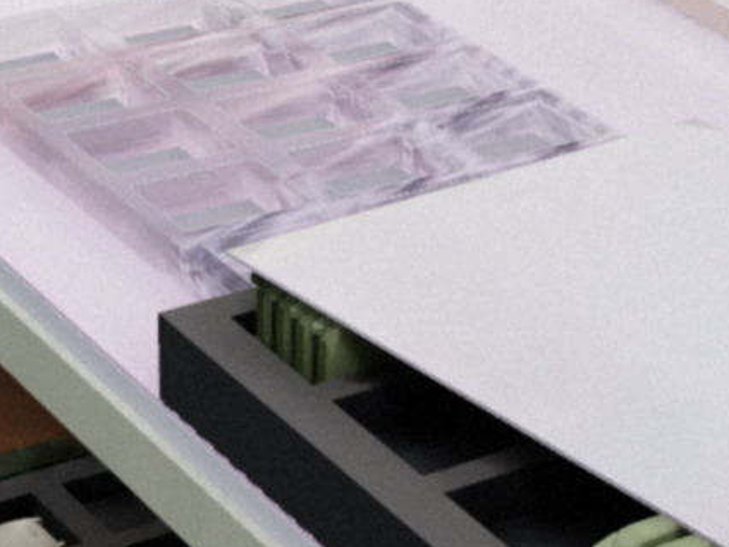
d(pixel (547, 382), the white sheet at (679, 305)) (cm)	7.6
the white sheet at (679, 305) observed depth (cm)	106.9
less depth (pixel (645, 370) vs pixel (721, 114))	pixel (645, 370)
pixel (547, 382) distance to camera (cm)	101.7
